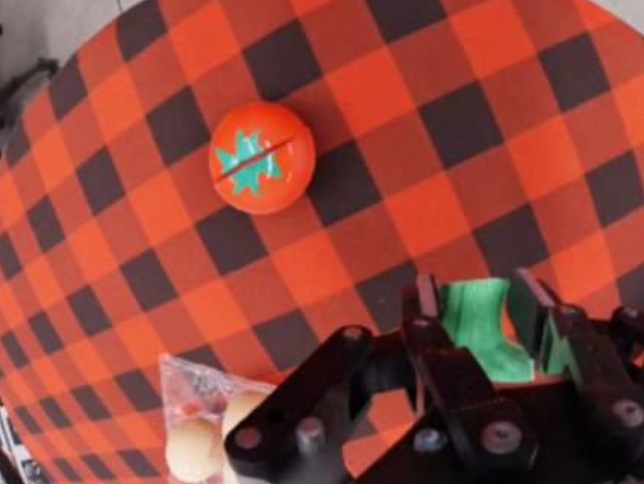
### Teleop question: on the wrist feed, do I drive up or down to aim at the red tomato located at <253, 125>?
up

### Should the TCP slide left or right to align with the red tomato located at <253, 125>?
left

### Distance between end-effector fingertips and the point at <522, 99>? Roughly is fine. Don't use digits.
twelve centimetres

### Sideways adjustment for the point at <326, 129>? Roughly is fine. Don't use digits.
left by seven centimetres

